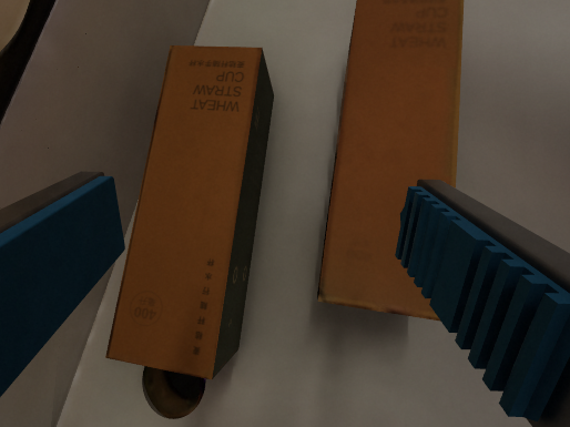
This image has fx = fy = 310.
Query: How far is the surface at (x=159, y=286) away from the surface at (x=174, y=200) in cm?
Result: 5.3cm.
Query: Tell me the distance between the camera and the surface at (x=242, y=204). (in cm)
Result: 20.0cm.
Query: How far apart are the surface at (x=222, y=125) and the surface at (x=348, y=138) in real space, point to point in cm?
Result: 8.0cm.
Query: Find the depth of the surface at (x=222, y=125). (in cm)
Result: 19.9cm.
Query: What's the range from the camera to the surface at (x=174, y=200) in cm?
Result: 19.4cm.
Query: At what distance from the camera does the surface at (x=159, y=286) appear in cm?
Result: 18.7cm.
